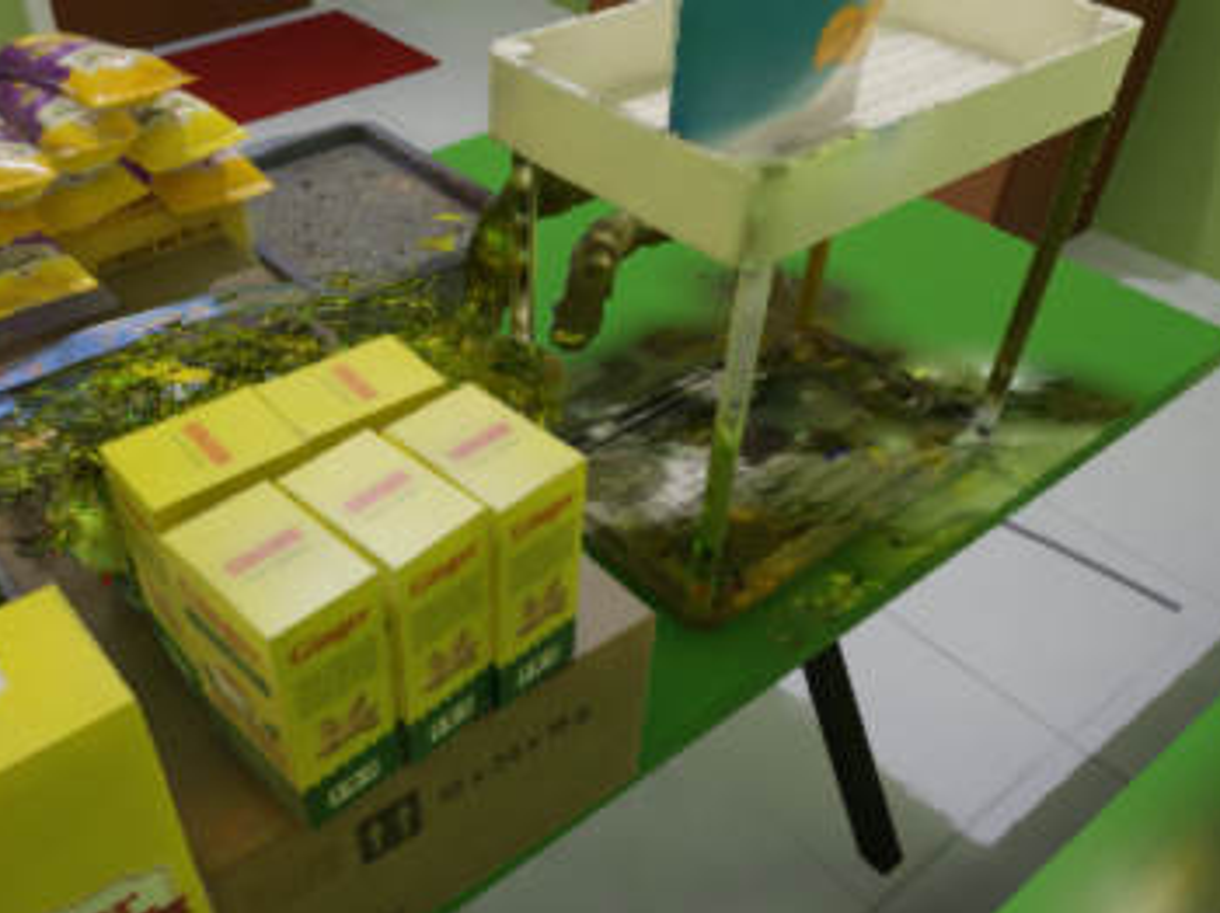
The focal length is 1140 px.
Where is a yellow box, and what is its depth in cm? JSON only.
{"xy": [308, 723], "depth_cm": 40.2}
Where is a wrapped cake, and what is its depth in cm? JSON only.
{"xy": [95, 148], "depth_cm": 66.0}
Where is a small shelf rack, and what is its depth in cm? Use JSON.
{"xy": [576, 99], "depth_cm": 55.3}
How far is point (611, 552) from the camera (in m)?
0.729
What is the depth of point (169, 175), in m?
0.737
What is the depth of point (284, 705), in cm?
38.7
